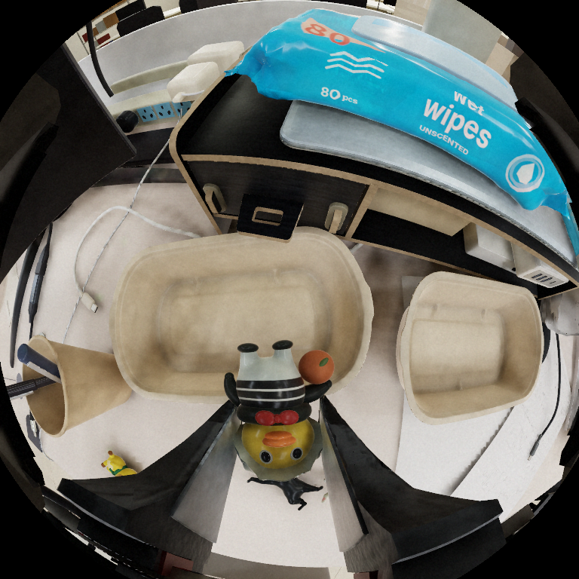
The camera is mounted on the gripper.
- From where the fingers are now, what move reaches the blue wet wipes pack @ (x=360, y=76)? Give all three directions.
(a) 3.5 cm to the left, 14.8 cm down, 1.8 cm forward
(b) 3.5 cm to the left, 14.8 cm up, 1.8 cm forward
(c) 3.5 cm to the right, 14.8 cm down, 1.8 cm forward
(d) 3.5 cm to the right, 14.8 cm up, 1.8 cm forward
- d
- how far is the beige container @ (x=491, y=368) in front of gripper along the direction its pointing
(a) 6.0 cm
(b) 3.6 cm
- a
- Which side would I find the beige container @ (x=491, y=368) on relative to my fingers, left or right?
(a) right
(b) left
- a
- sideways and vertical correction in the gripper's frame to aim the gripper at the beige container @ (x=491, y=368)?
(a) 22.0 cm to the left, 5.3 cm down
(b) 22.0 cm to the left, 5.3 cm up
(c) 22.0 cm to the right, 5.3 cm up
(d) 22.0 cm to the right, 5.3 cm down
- d
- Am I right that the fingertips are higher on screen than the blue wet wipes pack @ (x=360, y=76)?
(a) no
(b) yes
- a
